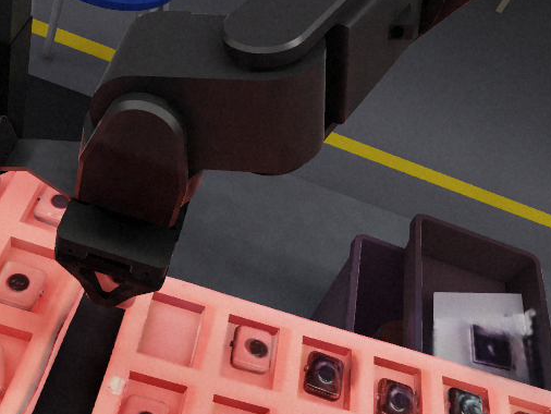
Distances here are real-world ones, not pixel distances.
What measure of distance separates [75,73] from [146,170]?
64.12 inches

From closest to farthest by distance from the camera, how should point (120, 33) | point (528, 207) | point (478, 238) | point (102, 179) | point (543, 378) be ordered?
point (102, 179)
point (543, 378)
point (478, 238)
point (120, 33)
point (528, 207)

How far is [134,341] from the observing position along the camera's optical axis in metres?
0.54

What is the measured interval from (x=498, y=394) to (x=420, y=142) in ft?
5.36

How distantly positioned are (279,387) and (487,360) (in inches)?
28.98

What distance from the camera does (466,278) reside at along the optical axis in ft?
4.49

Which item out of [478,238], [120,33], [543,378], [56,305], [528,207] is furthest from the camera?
[528,207]

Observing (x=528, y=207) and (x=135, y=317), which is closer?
(x=135, y=317)

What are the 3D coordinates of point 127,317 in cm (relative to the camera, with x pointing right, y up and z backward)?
(-12.2, -9.2, -55.0)

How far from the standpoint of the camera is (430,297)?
1300 mm

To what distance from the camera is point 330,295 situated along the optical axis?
142.7cm

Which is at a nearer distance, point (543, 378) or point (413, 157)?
point (543, 378)

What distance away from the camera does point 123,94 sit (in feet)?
1.04

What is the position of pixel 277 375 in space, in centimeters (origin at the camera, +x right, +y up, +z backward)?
(0.1, -14.2, -56.4)

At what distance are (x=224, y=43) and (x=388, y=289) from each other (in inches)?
46.85

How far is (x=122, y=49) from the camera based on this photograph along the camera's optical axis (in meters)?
0.33

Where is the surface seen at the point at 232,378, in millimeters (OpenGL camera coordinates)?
(-36, -145, -561)

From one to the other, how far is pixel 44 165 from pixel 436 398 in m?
0.41

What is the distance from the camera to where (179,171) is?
33.7cm

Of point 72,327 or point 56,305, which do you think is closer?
point 56,305

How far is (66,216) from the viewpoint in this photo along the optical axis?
0.38m

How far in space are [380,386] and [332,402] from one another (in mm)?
49

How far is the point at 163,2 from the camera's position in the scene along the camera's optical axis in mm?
1425
